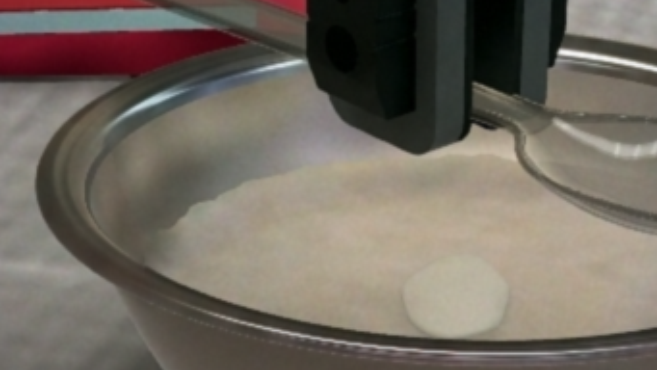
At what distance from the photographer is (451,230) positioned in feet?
2.44

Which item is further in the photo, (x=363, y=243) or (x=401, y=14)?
(x=363, y=243)

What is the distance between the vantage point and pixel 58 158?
0.71 meters

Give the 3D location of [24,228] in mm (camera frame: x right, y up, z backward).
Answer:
(-54, -8, -799)

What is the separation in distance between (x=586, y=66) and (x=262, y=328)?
0.13 metres

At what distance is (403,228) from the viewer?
0.74 meters

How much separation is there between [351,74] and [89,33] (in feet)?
0.89

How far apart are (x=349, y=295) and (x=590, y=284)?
0.129ft

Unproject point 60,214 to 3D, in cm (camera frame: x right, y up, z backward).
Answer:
(-4.1, -0.5, -68.8)

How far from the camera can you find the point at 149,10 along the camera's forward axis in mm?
862

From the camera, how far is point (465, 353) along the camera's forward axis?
0.64 metres

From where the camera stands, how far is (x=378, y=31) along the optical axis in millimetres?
590

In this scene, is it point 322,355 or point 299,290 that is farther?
point 299,290

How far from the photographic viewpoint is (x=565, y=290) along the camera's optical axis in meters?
0.72

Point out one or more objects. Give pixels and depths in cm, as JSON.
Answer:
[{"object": "spoon", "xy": [646, 178], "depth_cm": 59.2}]

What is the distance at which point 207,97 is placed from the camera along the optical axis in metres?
0.75

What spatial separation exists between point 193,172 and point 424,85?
15.1 cm
